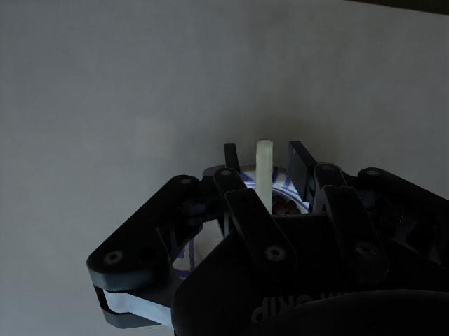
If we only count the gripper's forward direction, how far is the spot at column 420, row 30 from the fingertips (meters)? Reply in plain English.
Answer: Looking down the gripper's axis, the fingertips are behind the spot at column 420, row 30 by 0.066 m.
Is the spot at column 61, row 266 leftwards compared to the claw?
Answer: Yes.
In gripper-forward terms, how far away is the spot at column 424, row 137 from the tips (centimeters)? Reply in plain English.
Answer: For the fingertips to be even with the spot at column 424, row 137, the arm must advance 4.9 cm.
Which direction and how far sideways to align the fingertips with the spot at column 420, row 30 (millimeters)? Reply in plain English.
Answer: The left/right displacement of the spot at column 420, row 30 relative to the tool tip is 128 mm to the right.
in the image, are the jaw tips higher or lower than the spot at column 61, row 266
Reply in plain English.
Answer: In the image, the jaw tips appear higher than the spot at column 61, row 266.
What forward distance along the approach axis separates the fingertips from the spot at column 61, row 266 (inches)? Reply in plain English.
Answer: The gripper's remaining advance to be level with the spot at column 61, row 266 is 1.1 in.
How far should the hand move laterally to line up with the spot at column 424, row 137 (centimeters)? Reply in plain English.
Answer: To be in line with the spot at column 424, row 137, the fingertips should slide 14.5 cm to the right.
